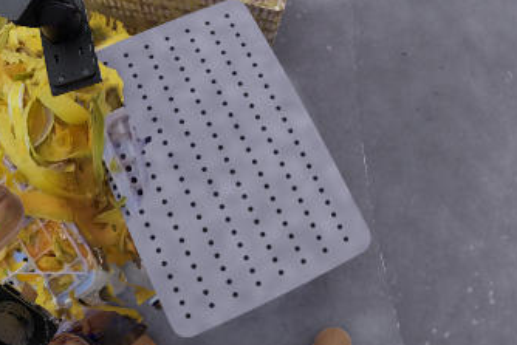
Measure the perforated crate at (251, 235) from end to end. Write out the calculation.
Actual span: about 48.5 cm
Edges: (146, 31), (278, 295)
Span in the image = sqrt((278 - 146)^2 + (295 - 31)^2) = 295 px
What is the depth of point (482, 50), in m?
1.100
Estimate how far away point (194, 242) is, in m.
0.685
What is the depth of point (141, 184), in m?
0.710
